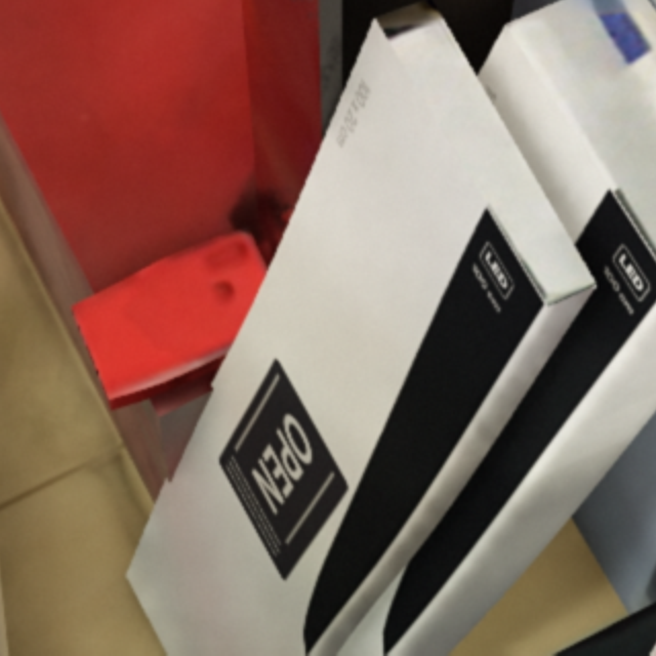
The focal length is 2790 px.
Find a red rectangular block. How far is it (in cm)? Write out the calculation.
Pixel: (148, 349)
Edges: (155, 262), (204, 374)
Size in pixels = √((204 - 155)² + (374 - 262)²) = 122 px
Real size ≈ 9.9 cm
Depth = focal length · real size / size in pixels = 2790 · 9.9 / 122 = 226.4 cm
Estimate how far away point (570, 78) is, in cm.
173.3
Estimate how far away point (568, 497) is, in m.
2.04
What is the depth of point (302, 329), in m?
2.05
